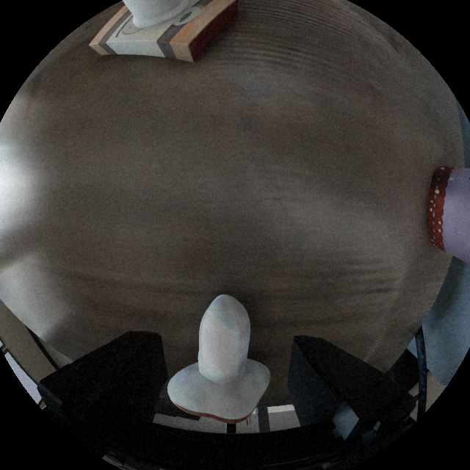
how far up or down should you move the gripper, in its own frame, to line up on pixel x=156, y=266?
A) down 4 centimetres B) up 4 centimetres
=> B) up 4 centimetres
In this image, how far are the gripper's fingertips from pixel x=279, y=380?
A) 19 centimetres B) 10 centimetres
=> B) 10 centimetres
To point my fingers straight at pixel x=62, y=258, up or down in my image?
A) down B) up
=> B) up
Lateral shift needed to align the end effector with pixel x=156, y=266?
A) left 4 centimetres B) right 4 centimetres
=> A) left 4 centimetres
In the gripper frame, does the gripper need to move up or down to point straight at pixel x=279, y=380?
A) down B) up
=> A) down
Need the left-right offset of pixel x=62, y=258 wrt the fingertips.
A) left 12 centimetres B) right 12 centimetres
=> A) left 12 centimetres
